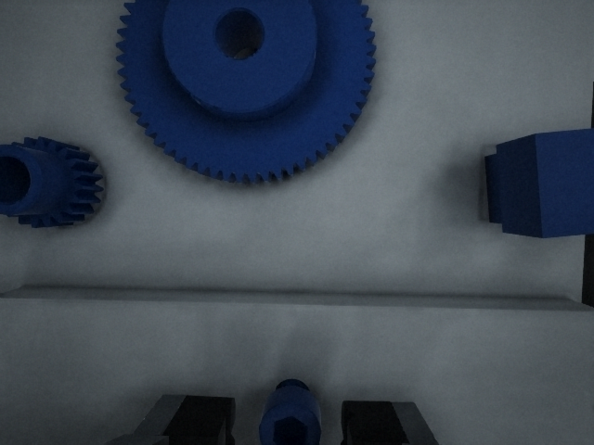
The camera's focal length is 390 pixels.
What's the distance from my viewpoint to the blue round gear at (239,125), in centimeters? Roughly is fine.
It's about 10 cm away.
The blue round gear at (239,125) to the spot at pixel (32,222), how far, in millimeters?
Close to 56 mm.
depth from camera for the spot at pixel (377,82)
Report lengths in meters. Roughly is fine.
About 0.10 m from the camera.
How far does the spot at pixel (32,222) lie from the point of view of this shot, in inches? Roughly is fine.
Around 4 in.
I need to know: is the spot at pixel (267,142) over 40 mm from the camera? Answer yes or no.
yes
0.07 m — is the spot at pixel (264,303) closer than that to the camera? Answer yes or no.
no
